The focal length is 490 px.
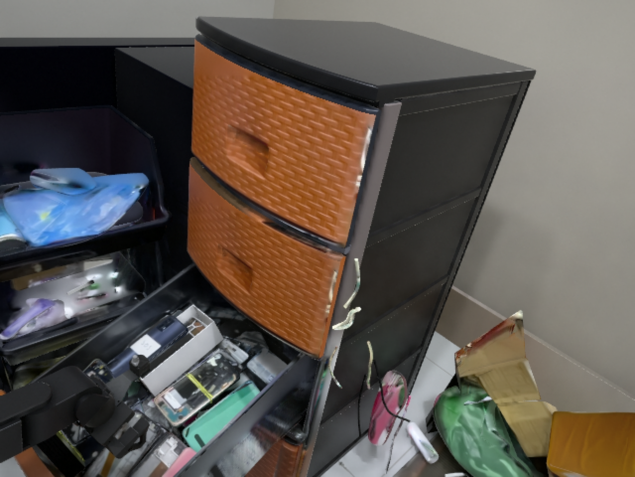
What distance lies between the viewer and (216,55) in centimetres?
79.2

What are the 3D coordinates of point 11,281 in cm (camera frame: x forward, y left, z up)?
(107.8, 67.6, -9.5)

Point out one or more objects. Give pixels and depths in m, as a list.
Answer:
- drawer (280, 285): 0.843 m
- cardboard box (520, 385): 1.205 m
- white box (157, 379): 0.983 m
- blue bag (77, 215): 0.963 m

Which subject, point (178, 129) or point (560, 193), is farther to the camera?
point (560, 193)

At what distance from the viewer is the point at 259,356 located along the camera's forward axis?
109.0 cm

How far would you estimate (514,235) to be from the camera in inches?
57.72

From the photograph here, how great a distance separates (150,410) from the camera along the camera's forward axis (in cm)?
100.4

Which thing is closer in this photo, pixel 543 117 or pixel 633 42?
pixel 633 42

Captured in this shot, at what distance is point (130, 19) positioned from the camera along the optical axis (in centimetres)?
152.6

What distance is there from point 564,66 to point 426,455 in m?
1.063

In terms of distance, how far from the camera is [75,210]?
96.8 cm

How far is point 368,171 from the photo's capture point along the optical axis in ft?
2.307

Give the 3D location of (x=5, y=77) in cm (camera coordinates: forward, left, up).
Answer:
(103.8, 66.4, 34.3)

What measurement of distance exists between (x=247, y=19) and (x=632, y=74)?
909 millimetres

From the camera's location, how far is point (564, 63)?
1.247 metres

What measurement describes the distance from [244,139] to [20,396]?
0.494m

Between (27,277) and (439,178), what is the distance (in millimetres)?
876

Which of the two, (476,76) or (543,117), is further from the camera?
(543,117)
